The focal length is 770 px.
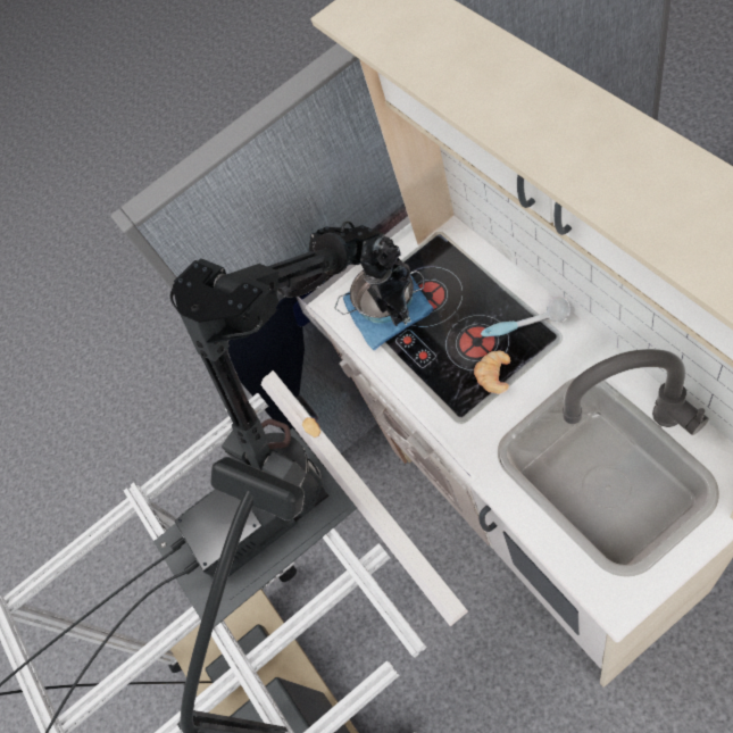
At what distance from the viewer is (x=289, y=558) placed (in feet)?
3.365

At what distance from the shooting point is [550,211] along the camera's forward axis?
31.83 inches

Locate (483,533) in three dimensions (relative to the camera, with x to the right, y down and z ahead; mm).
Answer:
(204, 291, 1333)

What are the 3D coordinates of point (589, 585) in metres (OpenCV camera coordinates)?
(0.268, 0.264, 0.923)

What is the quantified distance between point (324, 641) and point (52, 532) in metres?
0.769

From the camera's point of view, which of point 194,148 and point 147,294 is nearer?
point 147,294

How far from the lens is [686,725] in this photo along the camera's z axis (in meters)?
1.378

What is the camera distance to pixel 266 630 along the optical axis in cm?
154.8

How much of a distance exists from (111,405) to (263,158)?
1158 mm

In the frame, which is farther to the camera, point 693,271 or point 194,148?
point 194,148

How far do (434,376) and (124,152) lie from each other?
5.890ft

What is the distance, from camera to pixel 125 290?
2213 millimetres

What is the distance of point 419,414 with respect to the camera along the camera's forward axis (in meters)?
1.085

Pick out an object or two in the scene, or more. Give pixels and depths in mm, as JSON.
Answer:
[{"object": "tap spout", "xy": [630, 363], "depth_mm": 842}, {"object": "orange croissant", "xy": [482, 372], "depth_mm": 1059}, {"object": "spoon", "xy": [555, 311], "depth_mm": 1106}]

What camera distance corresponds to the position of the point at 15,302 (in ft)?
7.549

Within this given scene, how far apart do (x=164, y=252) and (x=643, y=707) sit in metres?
1.166

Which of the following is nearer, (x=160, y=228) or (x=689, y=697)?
(x=160, y=228)

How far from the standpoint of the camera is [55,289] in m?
2.286
